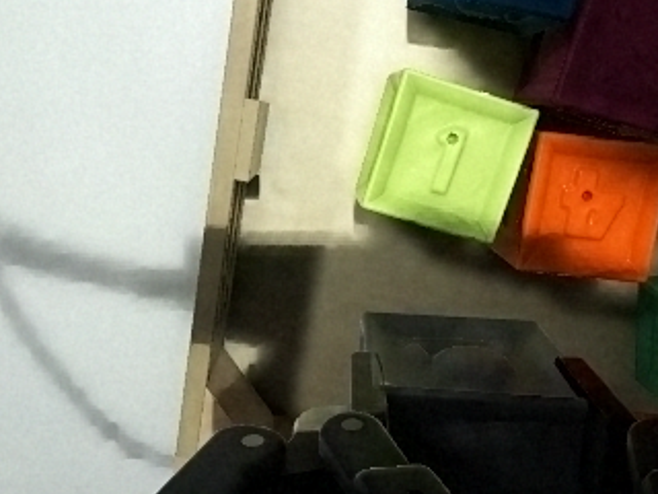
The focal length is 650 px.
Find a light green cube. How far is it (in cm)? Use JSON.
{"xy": [434, 173], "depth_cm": 24.5}
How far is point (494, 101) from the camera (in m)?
0.236
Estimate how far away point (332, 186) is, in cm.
29.4
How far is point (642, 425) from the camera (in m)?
0.126
